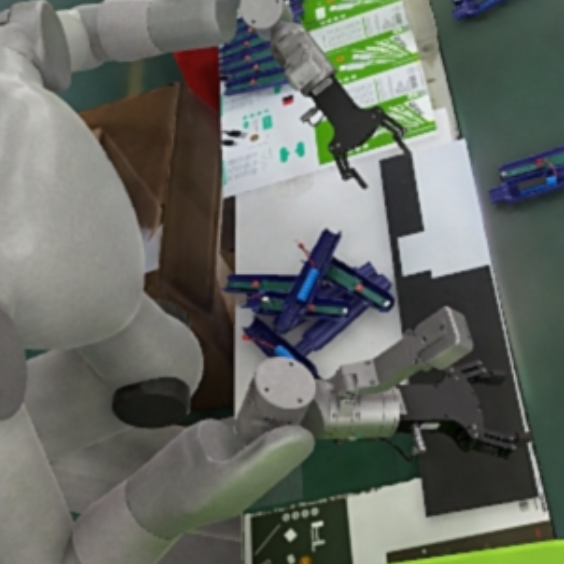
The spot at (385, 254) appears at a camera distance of 50.9 inches.
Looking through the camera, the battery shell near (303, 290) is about 48.8 inches away.
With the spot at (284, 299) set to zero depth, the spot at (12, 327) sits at -16.7 inches.
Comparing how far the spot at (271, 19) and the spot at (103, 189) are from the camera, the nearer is the spot at (103, 189).
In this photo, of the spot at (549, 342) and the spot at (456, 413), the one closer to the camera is the spot at (456, 413).
